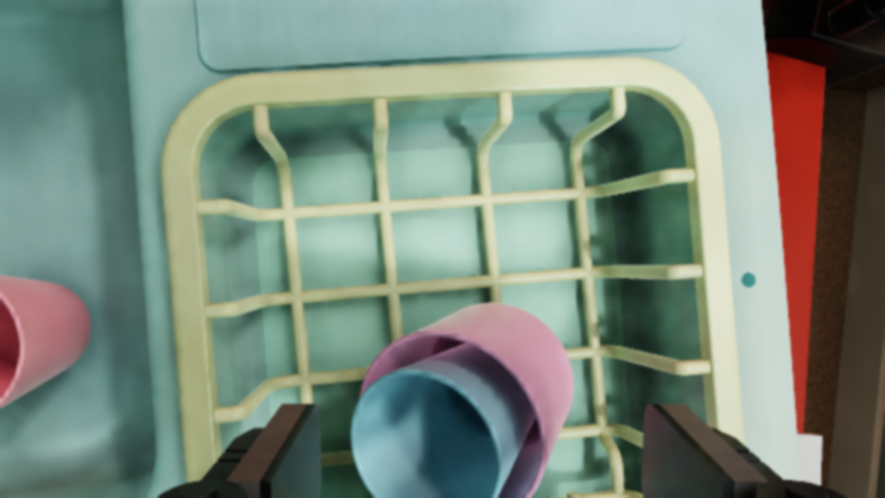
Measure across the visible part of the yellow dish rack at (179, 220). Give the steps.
Physical span ~ 13.9 cm
Edge pixels: (171, 297), (729, 272)
Span in pixels = sqrt((729 - 171)**2 + (297 - 272)**2) = 559 px
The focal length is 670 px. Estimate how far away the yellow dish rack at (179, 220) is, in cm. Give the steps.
Distance = focal length * physical span / span in pixels = 670 * 13.9 / 559 = 16.7 cm
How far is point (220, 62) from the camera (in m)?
0.164
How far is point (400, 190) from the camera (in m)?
0.209
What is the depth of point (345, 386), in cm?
20.6
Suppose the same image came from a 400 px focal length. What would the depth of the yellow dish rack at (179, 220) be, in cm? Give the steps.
Distance = focal length * physical span / span in pixels = 400 * 13.9 / 559 = 9.9 cm
